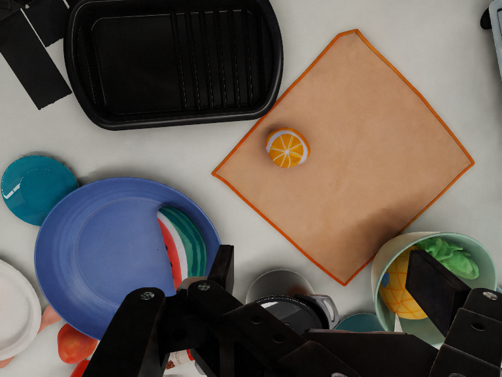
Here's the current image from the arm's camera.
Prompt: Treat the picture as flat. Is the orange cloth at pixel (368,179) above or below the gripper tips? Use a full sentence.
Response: The orange cloth at pixel (368,179) appears above the gripper tips in the picture.

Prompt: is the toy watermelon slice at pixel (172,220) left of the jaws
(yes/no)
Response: Yes

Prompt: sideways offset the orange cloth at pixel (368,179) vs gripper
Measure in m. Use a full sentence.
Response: Lining my fingers up with the orange cloth takes a sideways move of 0.12 meters to the right.

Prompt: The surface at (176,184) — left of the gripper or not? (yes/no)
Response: Yes

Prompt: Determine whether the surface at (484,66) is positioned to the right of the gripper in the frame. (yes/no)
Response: Yes

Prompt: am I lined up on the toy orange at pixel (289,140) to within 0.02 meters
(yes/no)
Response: No

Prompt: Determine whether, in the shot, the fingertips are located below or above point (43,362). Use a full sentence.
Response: The fingertips appear above point (43,362) in the shot.

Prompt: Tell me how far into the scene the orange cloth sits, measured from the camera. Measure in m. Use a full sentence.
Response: From the lens, the orange cloth is about 0.45 meters away.

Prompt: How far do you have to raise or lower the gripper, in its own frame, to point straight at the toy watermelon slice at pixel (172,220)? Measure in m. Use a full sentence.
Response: In the end effector's frame, the vertical correction needed to align with the toy watermelon slice at pixel (172,220) is 0.07 meters down.

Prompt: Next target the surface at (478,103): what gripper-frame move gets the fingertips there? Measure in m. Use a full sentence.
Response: Expressed in the hand's own frame, the displacement to the surface at (478,103) is 0.28 meters to the right, 0.08 meters up and 0.32 meters forward.

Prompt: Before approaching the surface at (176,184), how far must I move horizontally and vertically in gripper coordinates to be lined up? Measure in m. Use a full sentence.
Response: In the tool frame, pointing the fingers straight at the surface at (176,184) calls for a shift of 0.15 meters to the left and 0.03 meters down.

